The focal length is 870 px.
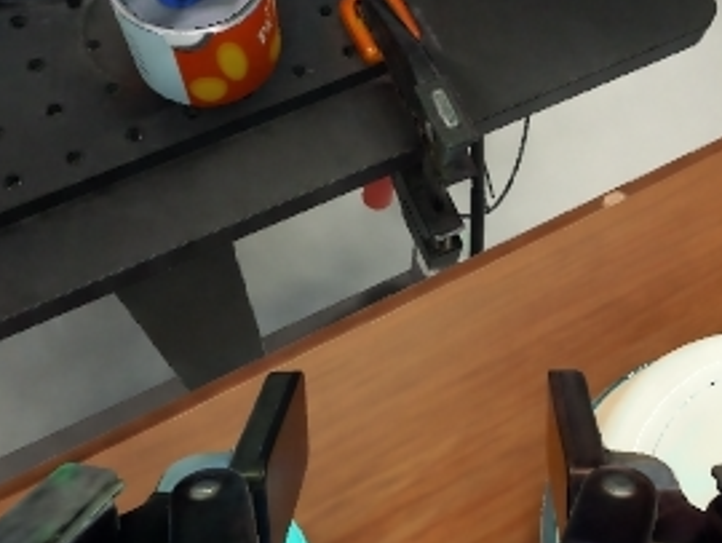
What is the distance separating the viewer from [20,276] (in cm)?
37.4

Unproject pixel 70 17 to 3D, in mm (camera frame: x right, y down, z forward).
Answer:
(-131, -116, 404)

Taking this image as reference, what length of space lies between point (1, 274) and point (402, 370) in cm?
17.3

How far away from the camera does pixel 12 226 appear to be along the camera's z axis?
382mm

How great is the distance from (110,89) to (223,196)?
70 millimetres

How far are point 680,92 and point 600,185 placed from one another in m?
0.213

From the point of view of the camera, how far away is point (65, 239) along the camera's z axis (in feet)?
1.246

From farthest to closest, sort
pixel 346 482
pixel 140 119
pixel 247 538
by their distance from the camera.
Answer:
1. pixel 140 119
2. pixel 346 482
3. pixel 247 538

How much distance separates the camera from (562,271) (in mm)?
329

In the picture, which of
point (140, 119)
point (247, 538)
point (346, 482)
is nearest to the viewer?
point (247, 538)

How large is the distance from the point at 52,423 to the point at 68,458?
2.608ft

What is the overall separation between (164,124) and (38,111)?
0.053 meters

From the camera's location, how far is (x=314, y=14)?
40.6cm

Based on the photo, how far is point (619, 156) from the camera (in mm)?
1193

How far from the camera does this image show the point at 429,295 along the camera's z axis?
0.325 metres

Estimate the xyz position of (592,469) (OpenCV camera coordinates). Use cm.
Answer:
(3.9, 3.3, 14.5)

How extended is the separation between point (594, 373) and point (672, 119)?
1008 mm

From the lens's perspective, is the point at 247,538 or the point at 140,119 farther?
the point at 140,119

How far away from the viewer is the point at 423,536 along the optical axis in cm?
29.7

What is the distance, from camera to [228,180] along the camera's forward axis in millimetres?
390

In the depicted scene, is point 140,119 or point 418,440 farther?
point 140,119

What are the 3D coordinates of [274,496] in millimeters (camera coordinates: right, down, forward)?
(-14, 38, 157)

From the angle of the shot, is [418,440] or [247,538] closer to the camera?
[247,538]
